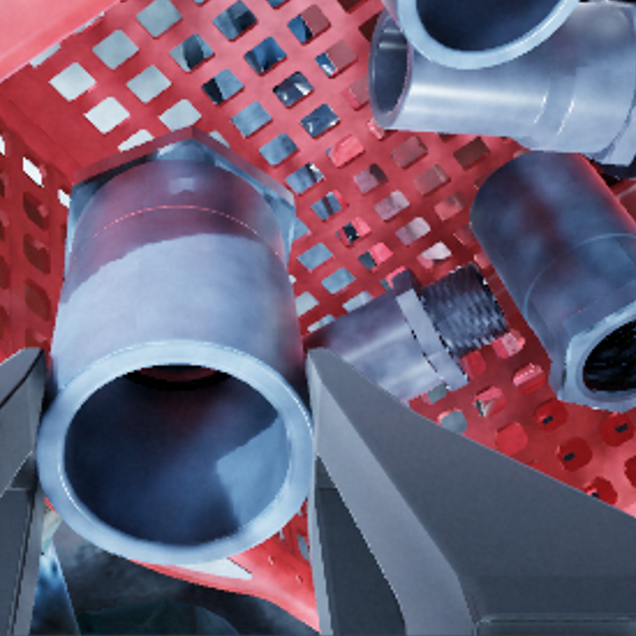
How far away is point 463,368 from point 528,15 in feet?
0.400

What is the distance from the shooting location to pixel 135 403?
17.2 centimetres

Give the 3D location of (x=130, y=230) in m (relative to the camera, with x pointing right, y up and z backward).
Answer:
(-0.025, 0.012, -0.159)

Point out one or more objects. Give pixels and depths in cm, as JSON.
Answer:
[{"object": "grey fitting", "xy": [186, 336], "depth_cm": 13.5}]

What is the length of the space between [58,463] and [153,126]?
0.136 m

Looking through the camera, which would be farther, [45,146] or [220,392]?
[45,146]

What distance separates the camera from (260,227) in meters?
0.170

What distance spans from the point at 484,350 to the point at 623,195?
5.4cm

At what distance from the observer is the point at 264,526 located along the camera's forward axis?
15.0 cm

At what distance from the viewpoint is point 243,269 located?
0.154m

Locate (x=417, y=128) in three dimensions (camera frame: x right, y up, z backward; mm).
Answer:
(21, 40, -254)

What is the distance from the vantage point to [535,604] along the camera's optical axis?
0.254 ft

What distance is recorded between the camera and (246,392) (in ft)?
0.562

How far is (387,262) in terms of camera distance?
0.316 m

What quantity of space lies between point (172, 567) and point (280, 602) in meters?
0.032

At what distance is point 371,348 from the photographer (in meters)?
0.304
